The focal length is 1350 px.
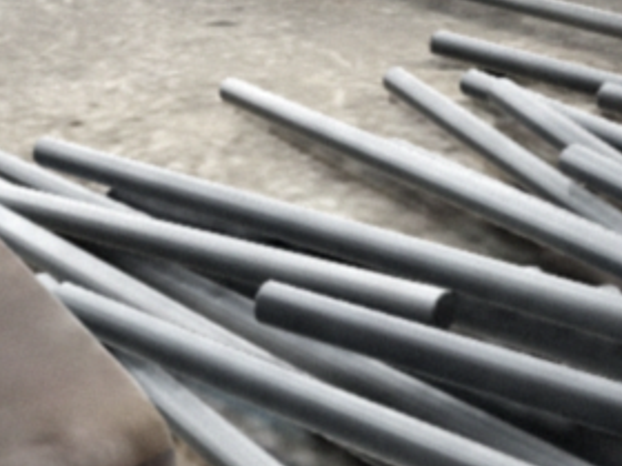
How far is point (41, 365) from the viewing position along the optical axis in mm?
77

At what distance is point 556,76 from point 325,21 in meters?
0.087

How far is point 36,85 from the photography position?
32.1 centimetres

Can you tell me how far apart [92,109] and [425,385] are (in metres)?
0.146

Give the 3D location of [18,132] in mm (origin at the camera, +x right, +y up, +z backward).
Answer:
(-64, 22, -289)

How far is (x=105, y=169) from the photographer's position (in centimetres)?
23.9

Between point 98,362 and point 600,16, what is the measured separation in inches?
11.53

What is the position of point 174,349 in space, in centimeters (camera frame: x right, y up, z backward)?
(-1.8, -1.5, -17.7)

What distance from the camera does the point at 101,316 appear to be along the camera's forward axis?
185mm

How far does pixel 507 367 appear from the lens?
16.5cm

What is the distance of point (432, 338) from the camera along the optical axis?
0.170 metres

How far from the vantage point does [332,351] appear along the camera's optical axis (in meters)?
0.188

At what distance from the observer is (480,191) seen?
0.752ft

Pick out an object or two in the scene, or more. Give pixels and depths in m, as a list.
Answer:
- steel rod [247, 380]: 0.171 m
- long grey rod [543, 7]: 0.364 m

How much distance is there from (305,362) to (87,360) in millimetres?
114
